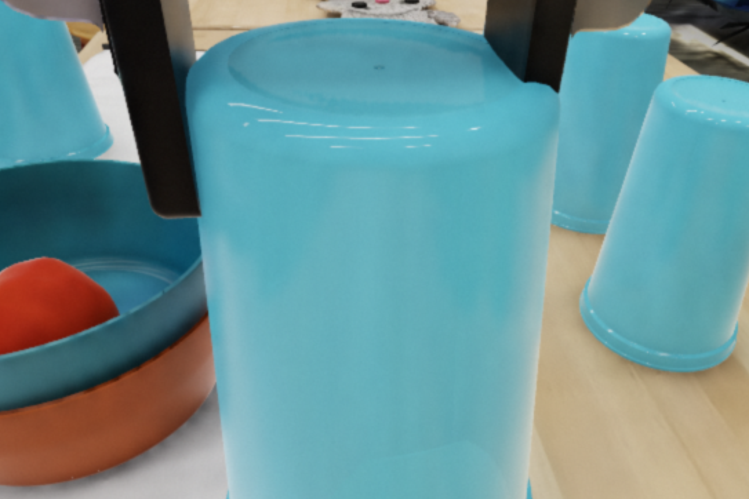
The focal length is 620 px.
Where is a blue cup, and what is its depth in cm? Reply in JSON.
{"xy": [672, 179], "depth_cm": 24.2}
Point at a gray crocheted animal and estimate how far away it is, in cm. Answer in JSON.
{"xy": [403, 2], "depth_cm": 76.6}
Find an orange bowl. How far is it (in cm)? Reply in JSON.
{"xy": [36, 451], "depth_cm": 19.1}
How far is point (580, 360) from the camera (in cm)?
28.1
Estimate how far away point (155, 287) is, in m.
0.267
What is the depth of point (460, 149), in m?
0.074
